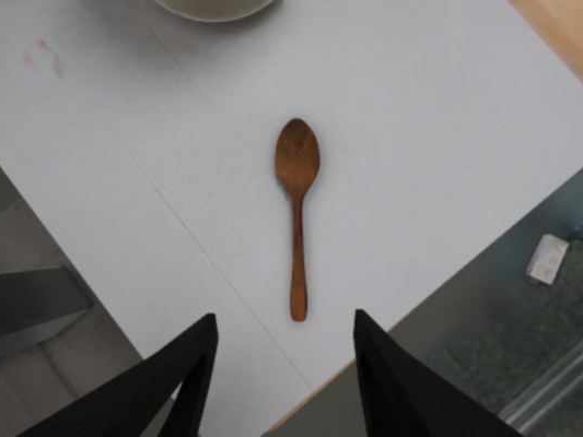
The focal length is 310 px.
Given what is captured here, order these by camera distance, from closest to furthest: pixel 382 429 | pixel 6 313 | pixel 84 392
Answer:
1. pixel 382 429
2. pixel 6 313
3. pixel 84 392

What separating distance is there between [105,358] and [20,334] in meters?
0.192

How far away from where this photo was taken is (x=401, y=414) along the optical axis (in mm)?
67

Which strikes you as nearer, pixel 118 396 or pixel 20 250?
pixel 118 396

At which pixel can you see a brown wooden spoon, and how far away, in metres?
(292, 164), 0.295 metres

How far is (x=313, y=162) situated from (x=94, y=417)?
0.825 ft

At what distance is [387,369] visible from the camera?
0.077 meters

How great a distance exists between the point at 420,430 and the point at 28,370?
0.881 m

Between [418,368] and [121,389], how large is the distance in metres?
0.071

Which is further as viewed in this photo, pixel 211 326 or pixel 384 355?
pixel 211 326

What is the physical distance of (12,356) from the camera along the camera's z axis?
65.9 centimetres

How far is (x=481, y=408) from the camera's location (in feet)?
0.196

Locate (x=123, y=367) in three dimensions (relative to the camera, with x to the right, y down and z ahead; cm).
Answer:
(-37.8, 33.7, 71.0)

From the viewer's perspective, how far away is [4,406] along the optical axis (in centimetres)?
59.5

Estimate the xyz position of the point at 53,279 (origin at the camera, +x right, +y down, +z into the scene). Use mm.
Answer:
(-506, 129, 678)

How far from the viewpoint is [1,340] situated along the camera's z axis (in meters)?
0.534

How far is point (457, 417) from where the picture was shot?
0.188 ft

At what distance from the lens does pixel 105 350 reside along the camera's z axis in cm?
71.4
